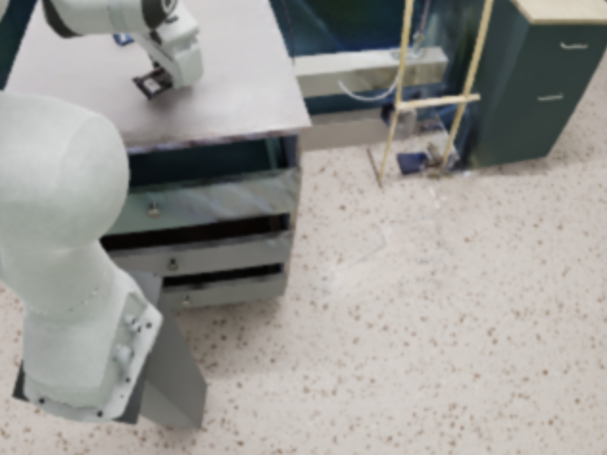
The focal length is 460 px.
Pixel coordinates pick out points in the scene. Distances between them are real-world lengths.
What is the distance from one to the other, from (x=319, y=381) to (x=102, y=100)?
1.038 meters

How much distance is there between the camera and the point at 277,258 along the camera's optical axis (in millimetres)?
1165

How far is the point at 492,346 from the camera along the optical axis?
4.828 ft

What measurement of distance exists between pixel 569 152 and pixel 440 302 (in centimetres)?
104.7

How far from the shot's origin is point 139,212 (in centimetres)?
86.9

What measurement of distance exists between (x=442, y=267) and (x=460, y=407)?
49.5 centimetres

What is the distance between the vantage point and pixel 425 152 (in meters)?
1.844

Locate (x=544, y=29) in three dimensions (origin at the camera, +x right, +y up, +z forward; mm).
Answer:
(788, 551, 1216)

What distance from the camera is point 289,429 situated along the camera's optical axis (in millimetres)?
1302

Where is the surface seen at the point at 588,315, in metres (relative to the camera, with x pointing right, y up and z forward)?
(1.106, -0.379, 1.536)

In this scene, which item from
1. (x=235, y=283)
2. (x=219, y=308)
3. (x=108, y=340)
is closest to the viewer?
(x=108, y=340)

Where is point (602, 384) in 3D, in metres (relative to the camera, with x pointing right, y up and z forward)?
(1.115, -0.610, 1.402)

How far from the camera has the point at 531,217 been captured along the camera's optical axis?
1741mm

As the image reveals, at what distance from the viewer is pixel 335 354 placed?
4.701 ft

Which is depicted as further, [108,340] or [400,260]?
[400,260]

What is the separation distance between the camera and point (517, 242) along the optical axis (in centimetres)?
168.0

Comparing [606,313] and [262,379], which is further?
[606,313]

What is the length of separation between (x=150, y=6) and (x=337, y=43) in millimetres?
1111

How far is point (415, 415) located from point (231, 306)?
27.45 inches

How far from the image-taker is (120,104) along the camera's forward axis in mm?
763

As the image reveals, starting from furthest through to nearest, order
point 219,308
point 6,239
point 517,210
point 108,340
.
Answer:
point 517,210 > point 219,308 > point 108,340 > point 6,239

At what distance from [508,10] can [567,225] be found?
92.5 cm
